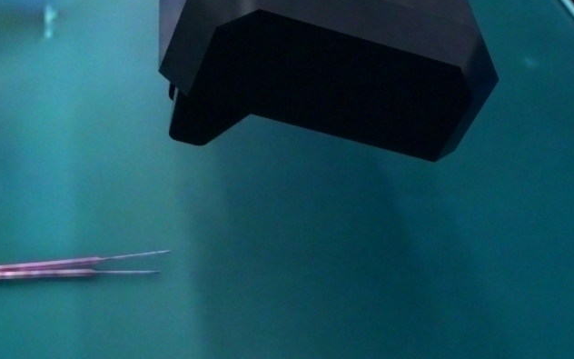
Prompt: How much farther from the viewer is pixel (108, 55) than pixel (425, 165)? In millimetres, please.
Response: roughly 62mm

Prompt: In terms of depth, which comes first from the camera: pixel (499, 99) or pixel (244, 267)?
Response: pixel (244, 267)

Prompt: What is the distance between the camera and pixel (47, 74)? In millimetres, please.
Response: roughly 409mm

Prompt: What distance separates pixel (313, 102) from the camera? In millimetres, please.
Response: roughly 201mm

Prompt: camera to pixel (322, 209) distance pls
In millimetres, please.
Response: roughly 340mm

